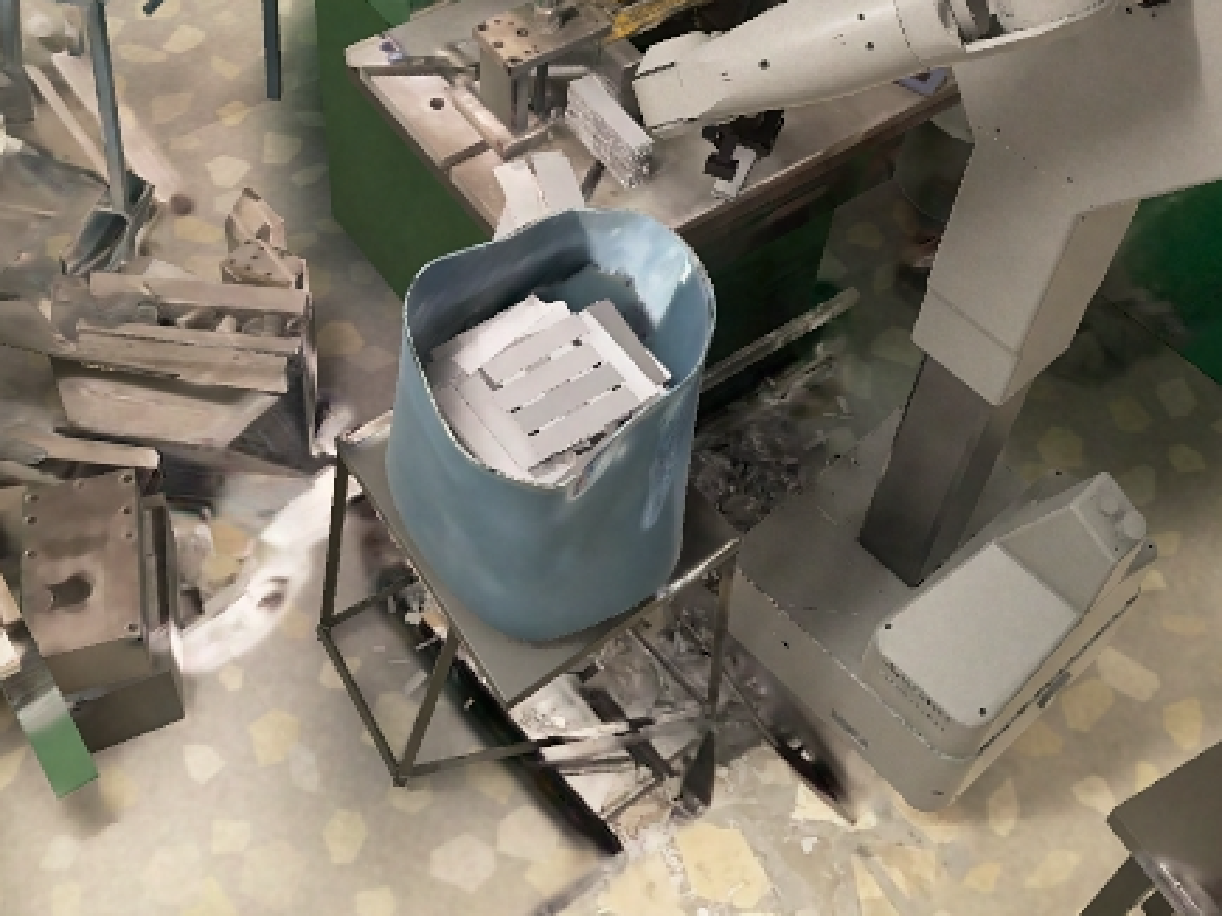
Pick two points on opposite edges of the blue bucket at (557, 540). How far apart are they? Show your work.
True size ≈ 54.8 cm
Edge pixels: (519, 637), (572, 208)
Size in the image = sqrt((572 - 519)^2 + (637 - 208)^2) = 432 px
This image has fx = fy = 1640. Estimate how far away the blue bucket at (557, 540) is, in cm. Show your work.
Distance = focal length * true size / size in the image = 1640 * 54.8 / 432 = 208.0 cm
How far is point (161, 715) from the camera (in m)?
2.64
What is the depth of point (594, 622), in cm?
212.1
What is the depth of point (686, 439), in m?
2.02
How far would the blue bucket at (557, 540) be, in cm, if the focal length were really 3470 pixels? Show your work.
Distance = focal length * true size / size in the image = 3470 * 54.8 / 432 = 440.2 cm
